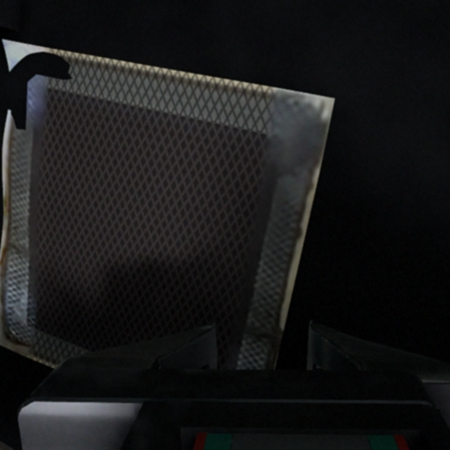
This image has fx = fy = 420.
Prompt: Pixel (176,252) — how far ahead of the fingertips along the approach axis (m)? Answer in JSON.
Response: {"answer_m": 0.026}

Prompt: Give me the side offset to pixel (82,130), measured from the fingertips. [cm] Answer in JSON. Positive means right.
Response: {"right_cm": -7.5}

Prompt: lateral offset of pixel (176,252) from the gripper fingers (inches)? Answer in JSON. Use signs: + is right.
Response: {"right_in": -1.4}

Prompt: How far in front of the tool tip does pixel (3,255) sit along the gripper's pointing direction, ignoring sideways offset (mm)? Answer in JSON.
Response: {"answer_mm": 54}

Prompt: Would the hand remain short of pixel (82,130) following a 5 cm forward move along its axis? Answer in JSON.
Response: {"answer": false}

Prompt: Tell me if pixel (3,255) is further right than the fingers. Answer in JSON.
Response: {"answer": false}

